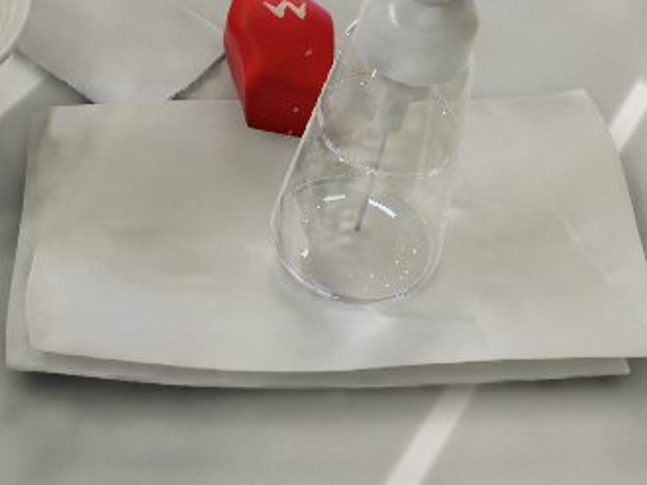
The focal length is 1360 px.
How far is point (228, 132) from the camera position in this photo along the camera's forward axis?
0.592 meters

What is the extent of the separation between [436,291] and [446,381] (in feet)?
0.139

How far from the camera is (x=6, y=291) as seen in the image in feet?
1.712

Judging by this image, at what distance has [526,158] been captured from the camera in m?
0.608

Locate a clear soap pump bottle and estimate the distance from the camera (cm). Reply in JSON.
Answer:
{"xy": [389, 142], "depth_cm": 48.6}

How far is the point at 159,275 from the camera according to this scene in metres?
0.529

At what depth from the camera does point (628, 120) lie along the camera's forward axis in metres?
0.653

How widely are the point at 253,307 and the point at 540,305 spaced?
0.376 feet

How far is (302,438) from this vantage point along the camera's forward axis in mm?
505

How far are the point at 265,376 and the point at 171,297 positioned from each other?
0.047 meters

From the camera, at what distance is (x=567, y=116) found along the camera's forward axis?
61.8cm

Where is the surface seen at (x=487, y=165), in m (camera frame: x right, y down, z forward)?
(0.072, -0.034, 0.605)

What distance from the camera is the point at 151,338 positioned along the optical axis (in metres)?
0.497

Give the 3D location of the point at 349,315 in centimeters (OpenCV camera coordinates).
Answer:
(1.0, 2.8, 53.9)
